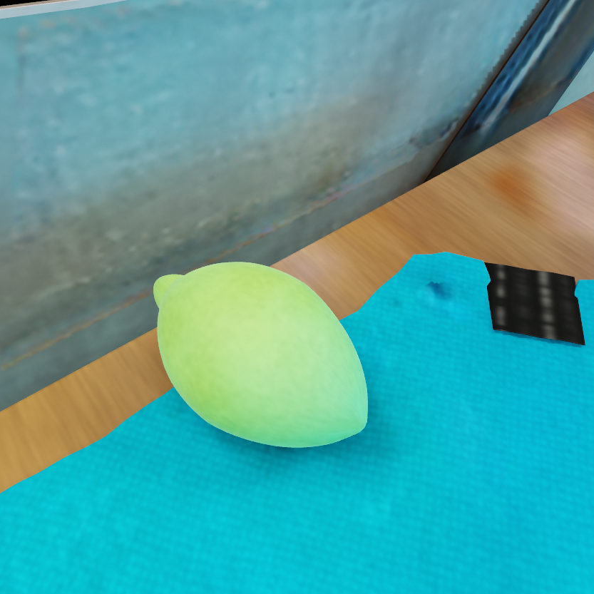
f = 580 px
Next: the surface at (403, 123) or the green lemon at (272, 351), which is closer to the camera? The green lemon at (272, 351).
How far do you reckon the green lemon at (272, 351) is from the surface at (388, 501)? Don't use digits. Fifty-nine millimetres.
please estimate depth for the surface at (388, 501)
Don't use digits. One hundred sixty-seven millimetres.
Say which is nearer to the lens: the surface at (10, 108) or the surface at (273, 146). The surface at (10, 108).
